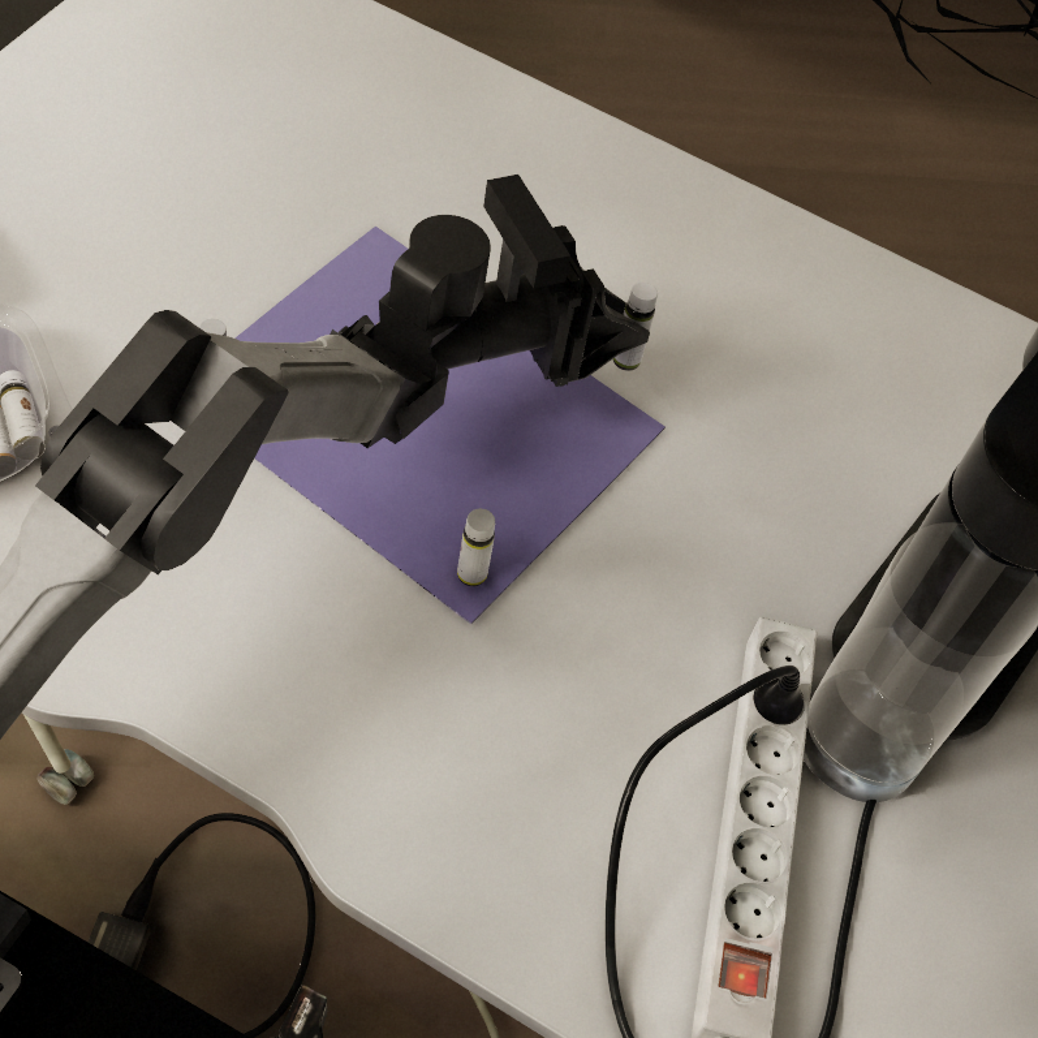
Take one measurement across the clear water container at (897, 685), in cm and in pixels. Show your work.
Physical span: about 9.2 cm
Edge pixels: (841, 648), (957, 724)
Span in the image = sqrt((957 - 841)^2 + (724 - 648)^2) = 139 px
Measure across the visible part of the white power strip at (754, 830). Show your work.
Physical span: about 5.3 cm
Edge pixels: (721, 826), (794, 836)
Span in the image = sqrt((794 - 721)^2 + (836 - 826)^2) = 74 px
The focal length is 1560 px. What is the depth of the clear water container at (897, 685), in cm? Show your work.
Depth = focal length * physical span / span in the image = 1560 * 9.2 / 139 = 103.3 cm
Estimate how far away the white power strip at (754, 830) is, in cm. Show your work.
Depth = focal length * physical span / span in the image = 1560 * 5.3 / 74 = 111.7 cm
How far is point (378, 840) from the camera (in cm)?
110.1
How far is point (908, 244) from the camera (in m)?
2.550
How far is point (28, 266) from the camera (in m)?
1.350
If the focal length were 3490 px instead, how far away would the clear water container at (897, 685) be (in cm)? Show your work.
Depth = focal length * physical span / span in the image = 3490 * 9.2 / 139 = 231.0 cm
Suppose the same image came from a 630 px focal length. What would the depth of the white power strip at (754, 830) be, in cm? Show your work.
Depth = focal length * physical span / span in the image = 630 * 5.3 / 74 = 45.1 cm
